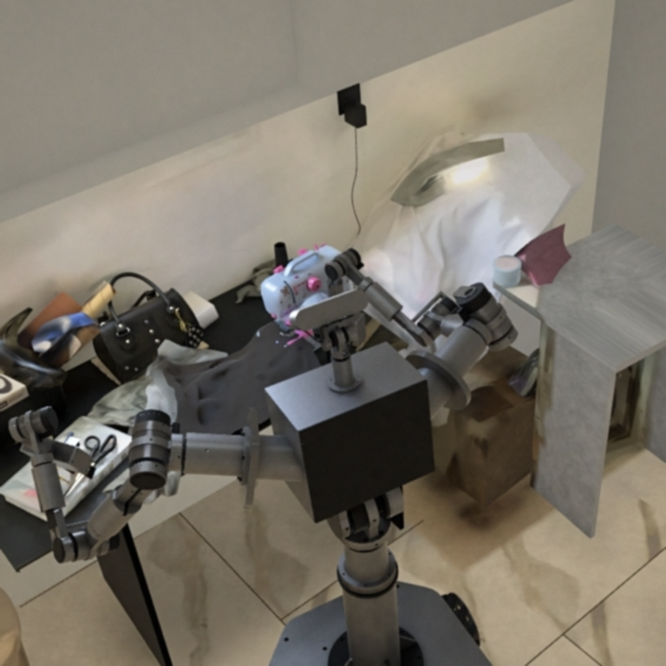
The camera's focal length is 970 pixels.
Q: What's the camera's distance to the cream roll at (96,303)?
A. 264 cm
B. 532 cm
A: A.
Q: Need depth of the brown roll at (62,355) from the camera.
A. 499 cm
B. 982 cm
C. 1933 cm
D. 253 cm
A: D.
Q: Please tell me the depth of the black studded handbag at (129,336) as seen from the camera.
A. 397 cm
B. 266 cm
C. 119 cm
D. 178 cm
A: B.
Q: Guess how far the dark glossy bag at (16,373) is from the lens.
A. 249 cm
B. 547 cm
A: A.
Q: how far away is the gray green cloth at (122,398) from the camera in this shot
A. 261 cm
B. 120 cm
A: A.
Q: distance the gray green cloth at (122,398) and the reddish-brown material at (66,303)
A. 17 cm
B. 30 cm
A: B.
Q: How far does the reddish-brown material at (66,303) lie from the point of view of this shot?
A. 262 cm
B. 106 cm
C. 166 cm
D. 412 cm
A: A.
